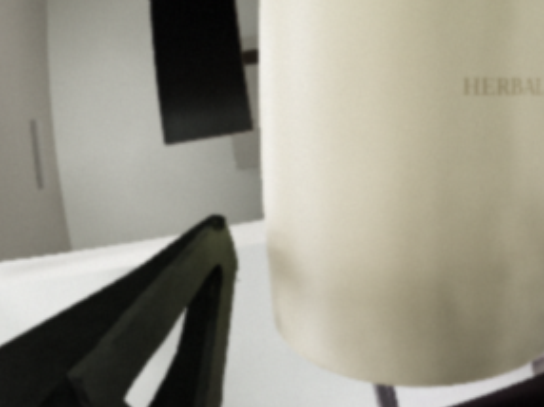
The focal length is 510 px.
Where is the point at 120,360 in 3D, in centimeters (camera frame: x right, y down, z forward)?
(-2.5, 2.6, 7.9)

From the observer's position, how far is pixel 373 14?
81 millimetres

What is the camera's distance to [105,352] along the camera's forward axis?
0.075 meters

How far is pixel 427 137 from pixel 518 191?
2.0cm

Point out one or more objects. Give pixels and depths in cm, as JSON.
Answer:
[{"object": "green bottle", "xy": [394, 212], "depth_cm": 8.7}]

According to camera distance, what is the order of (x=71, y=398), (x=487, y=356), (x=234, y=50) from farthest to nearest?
(x=234, y=50), (x=487, y=356), (x=71, y=398)

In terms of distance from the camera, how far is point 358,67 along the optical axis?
3.31 inches

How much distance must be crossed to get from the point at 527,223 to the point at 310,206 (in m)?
0.041

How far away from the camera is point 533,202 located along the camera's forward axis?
85 mm

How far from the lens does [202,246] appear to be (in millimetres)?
110

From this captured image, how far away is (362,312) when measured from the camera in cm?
9.5

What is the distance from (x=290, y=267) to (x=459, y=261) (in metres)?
0.036

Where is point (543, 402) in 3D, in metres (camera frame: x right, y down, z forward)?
(0.765, 0.634, 1.299)

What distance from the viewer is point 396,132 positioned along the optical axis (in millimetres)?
83

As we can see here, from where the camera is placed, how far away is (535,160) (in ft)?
0.273

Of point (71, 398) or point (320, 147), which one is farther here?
point (320, 147)

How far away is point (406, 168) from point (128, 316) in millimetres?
54

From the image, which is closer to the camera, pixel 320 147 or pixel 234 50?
pixel 320 147
